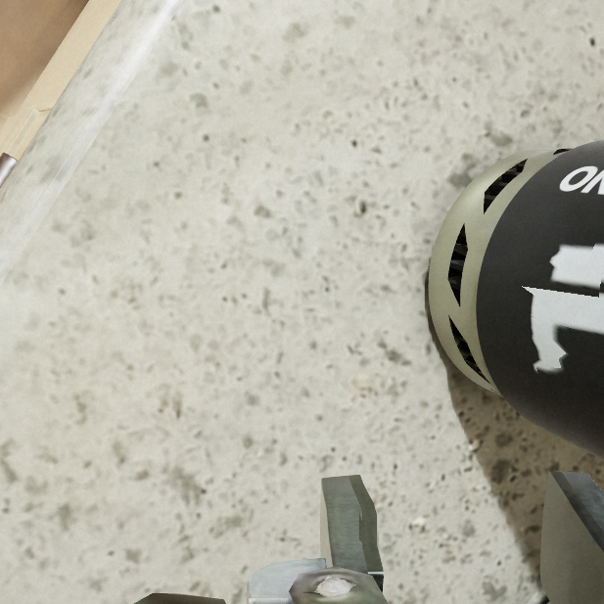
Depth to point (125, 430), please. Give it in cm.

Roughly 32.5 cm.

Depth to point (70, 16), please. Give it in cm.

Roughly 111.5 cm.

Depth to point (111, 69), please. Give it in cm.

Roughly 30.8 cm.

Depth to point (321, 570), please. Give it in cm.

Roughly 12.5 cm.

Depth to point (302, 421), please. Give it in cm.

Roughly 34.8 cm.

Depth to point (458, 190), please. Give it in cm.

Roughly 35.5 cm.

